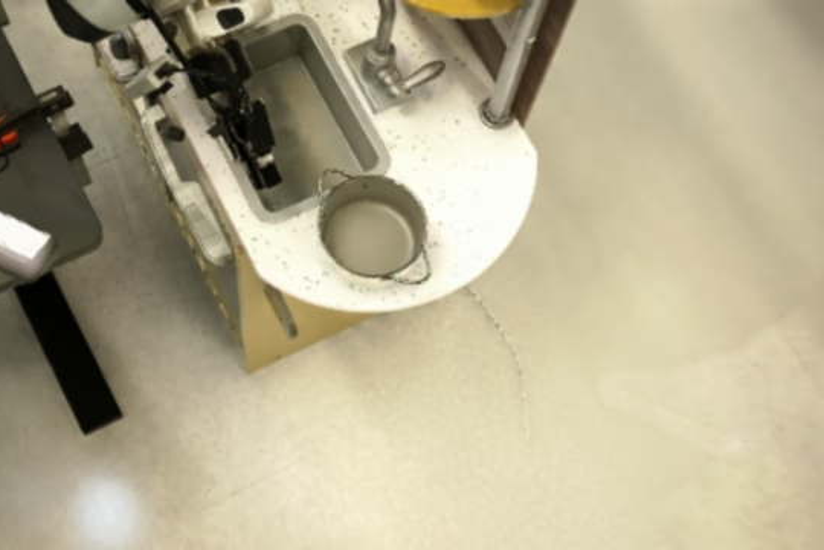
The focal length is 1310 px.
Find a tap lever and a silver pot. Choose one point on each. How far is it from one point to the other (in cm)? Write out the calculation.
Tap lever: pixel (424, 75), depth ≈ 161.2 cm
Silver pot: pixel (356, 240), depth ≈ 159.6 cm
Difference across the image ≈ 22.0 cm
Depth difference = 161.2 - 159.6 = 1.6 cm
Distance = √(difference across the image² + depth difference²) = √(22.0² + 1.6²) = 22.1 cm
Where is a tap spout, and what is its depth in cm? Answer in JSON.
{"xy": [385, 11], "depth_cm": 151.5}
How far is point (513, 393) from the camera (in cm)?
212.9
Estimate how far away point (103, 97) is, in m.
2.275
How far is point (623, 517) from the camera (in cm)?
206.9
